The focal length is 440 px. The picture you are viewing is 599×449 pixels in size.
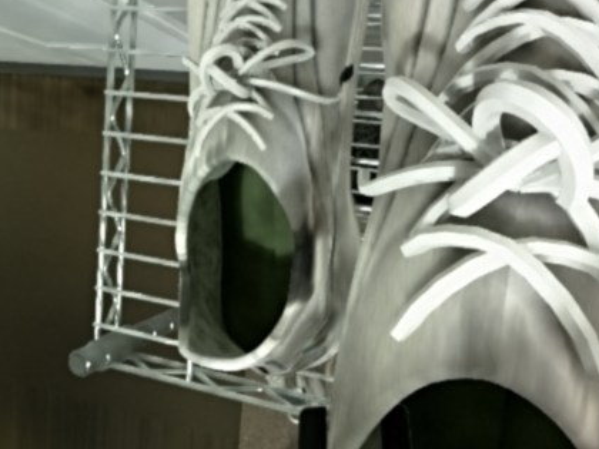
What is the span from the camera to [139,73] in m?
1.331

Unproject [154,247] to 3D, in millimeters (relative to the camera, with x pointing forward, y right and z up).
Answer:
(1399, -434, -70)

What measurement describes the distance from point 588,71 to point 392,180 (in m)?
0.046

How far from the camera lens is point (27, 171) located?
1.540 meters

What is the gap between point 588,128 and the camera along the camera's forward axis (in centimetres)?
7.3

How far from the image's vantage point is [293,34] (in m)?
0.220

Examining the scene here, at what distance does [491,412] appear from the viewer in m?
0.137

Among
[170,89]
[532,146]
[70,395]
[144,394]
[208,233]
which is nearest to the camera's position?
[532,146]

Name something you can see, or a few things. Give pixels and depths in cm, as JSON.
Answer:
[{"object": "wire rack", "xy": [129, 347], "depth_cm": 38.2}]

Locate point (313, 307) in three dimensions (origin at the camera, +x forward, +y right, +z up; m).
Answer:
(0.221, 0.007, -0.041)

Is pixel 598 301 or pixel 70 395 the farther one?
pixel 70 395

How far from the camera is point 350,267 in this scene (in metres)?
0.261

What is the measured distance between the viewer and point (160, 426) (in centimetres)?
144.9

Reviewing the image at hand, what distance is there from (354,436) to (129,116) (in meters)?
0.349

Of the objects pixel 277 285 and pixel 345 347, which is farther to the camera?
pixel 277 285

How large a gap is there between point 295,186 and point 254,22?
0.083m

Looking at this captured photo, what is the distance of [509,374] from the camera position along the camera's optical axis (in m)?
0.065
